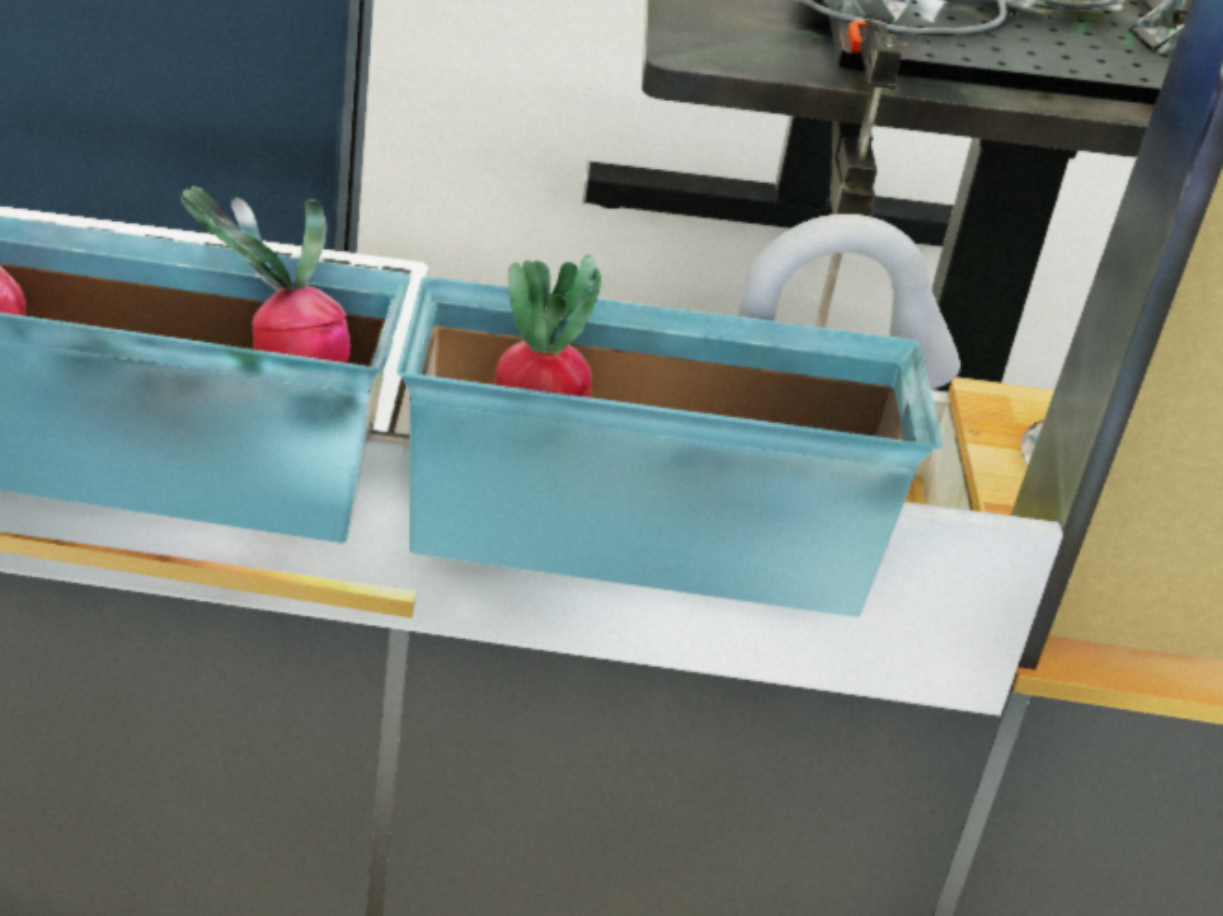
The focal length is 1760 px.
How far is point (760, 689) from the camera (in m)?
0.972
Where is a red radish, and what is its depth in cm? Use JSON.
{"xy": [317, 317], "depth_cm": 88.3}
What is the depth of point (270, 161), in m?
1.722
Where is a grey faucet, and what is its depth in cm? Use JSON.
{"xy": [801, 248], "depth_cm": 90.1}
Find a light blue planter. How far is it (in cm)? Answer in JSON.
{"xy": [730, 414], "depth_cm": 92.5}
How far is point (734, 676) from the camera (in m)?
0.966
